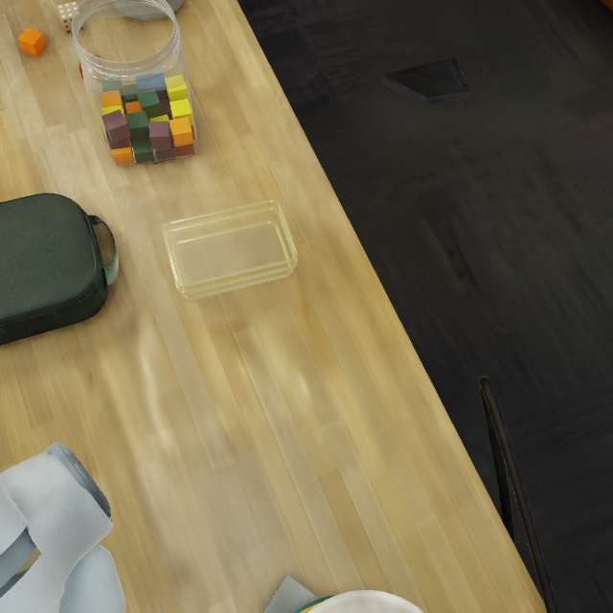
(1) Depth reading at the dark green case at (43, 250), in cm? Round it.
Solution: 79 centimeters
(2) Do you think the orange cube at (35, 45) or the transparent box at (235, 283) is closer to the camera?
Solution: the transparent box
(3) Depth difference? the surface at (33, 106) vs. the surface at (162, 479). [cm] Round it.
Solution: 19 centimeters
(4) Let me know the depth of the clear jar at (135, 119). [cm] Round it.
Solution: 84 centimeters
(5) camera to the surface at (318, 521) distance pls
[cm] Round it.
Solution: 76 centimeters
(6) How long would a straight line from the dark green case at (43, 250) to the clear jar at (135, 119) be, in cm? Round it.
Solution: 20 centimeters
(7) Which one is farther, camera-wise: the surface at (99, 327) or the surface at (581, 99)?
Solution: the surface at (581, 99)
